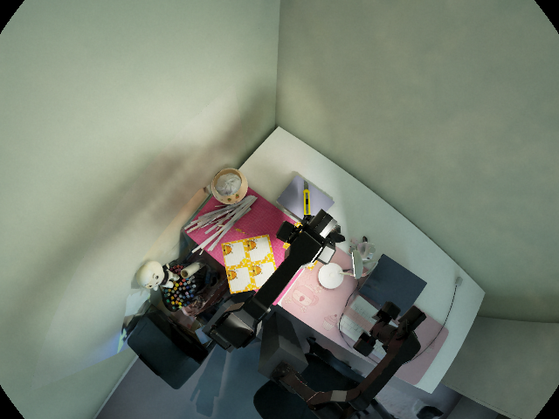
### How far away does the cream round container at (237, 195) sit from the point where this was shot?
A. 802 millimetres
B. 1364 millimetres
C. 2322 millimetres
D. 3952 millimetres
A.

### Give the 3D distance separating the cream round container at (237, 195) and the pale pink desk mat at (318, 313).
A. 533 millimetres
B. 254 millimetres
A.

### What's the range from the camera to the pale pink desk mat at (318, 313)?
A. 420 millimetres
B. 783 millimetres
B.

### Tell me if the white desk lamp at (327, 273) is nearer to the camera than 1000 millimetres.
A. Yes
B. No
A.

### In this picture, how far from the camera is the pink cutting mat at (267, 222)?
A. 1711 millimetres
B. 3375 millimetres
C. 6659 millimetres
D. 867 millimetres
D.

